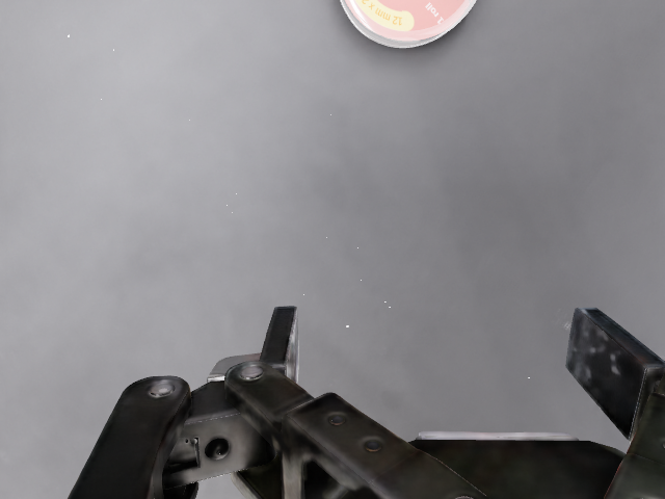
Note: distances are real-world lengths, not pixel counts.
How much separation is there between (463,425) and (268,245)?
161 mm

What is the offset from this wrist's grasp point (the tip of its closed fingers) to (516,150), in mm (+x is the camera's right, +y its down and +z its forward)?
(62, -74, 83)

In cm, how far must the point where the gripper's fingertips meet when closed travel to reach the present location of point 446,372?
13.2

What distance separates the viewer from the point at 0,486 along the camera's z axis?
0.962 feet

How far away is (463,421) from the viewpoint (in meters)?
0.298

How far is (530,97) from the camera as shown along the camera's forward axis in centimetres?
24.5

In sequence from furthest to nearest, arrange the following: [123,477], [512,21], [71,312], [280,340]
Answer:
[71,312] → [512,21] → [280,340] → [123,477]

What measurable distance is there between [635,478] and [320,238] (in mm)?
197

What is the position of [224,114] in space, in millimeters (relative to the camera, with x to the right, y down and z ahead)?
(-52, -65, 240)

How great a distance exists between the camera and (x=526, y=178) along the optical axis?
257 millimetres

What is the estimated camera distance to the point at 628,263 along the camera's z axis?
27.4 centimetres

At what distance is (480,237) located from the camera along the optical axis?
10.44 inches

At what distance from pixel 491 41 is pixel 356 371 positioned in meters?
0.186

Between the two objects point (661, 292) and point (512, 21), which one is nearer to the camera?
point (512, 21)

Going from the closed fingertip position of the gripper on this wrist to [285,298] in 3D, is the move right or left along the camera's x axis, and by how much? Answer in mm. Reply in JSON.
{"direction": "left", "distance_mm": 57}

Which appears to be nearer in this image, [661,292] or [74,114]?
[74,114]

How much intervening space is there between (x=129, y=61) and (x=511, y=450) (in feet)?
0.742

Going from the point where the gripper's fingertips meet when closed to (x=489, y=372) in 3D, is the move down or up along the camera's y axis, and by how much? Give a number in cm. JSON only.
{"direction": "down", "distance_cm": 4.8}

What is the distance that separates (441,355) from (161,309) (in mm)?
157

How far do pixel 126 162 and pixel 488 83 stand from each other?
0.595 ft

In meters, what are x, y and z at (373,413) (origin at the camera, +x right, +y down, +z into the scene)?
(0.024, 0.096, 0.293)

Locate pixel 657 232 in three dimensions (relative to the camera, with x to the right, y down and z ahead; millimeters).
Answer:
(176, -9, 270)

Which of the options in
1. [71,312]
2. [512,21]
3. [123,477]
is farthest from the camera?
[71,312]

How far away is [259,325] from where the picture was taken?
0.273 meters

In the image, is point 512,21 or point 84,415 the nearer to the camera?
point 512,21

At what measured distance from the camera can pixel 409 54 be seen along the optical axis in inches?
9.32

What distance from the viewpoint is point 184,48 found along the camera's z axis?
0.756ft
